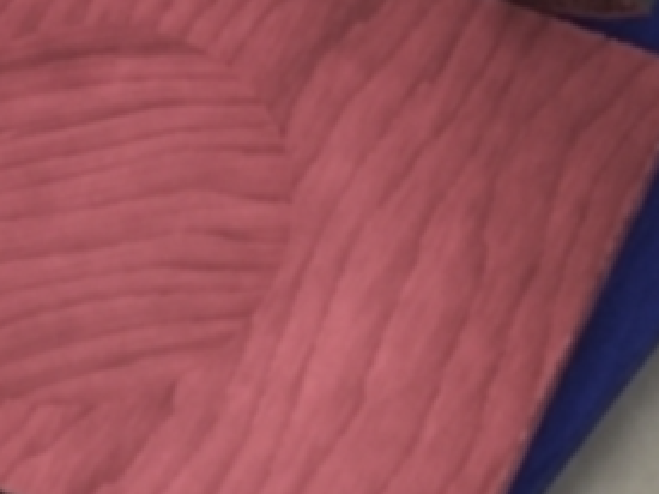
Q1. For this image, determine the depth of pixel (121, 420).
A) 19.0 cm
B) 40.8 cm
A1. B

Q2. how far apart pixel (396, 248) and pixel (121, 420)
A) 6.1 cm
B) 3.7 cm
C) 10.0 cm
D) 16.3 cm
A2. B

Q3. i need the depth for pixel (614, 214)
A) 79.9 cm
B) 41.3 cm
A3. B

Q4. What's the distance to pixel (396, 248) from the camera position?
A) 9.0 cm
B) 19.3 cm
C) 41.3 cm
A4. C

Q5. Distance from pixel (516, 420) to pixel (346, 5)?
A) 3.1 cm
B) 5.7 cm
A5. B

